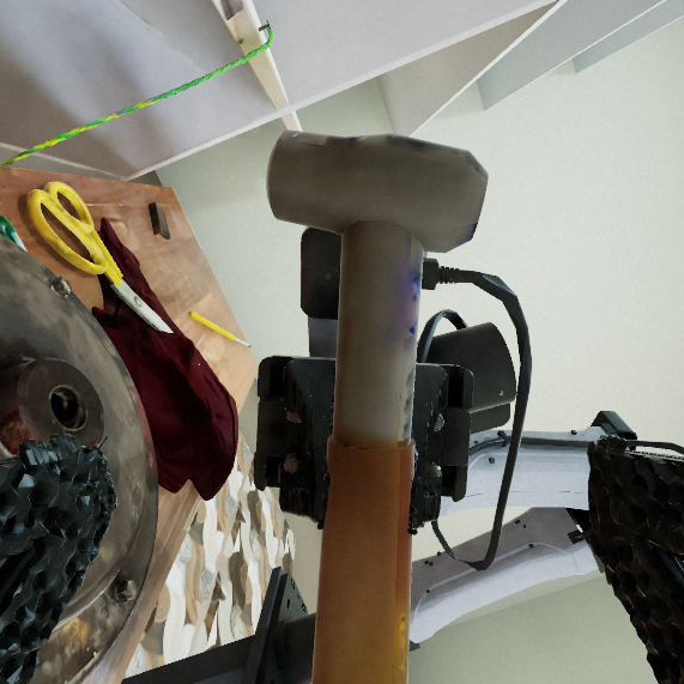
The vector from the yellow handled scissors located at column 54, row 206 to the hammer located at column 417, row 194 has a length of 390 mm.
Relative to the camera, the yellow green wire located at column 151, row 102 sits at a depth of 366 mm.
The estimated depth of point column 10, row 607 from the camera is 63 mm.
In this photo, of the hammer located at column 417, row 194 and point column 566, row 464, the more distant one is point column 566, row 464.
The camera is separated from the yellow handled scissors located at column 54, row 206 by 392 mm.
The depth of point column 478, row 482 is 335 mm.
